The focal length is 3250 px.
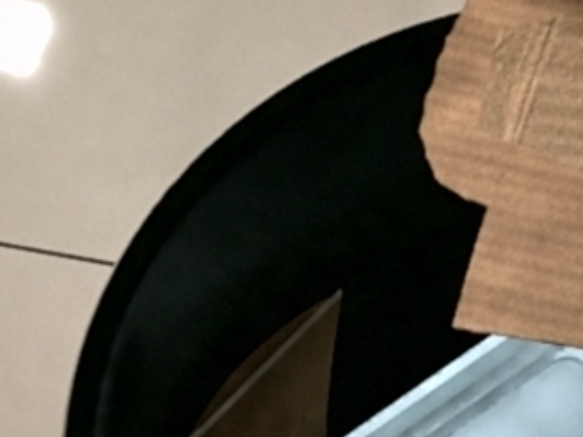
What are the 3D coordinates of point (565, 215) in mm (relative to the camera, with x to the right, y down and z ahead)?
(56, -1, 663)

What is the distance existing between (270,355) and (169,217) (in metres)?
0.083

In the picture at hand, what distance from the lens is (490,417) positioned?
37.92 inches

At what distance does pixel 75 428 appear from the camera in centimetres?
83.2

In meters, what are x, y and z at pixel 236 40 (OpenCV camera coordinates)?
(-0.021, -0.068, 1.235)

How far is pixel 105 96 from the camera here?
122.8 cm

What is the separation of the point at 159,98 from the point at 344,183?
32.0 centimetres

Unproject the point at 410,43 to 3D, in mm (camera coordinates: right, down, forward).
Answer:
(32, -47, 883)

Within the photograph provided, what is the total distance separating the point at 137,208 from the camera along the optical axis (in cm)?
120.0

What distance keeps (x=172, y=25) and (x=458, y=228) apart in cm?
31.4

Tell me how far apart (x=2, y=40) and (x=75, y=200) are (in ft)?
0.266

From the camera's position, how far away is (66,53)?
1241 millimetres

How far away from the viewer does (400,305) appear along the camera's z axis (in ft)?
3.168

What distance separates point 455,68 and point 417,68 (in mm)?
192

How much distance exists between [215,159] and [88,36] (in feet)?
1.252

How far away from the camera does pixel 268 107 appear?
34.55 inches

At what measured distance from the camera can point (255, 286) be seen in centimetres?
91.5

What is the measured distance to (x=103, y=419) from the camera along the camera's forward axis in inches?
33.11
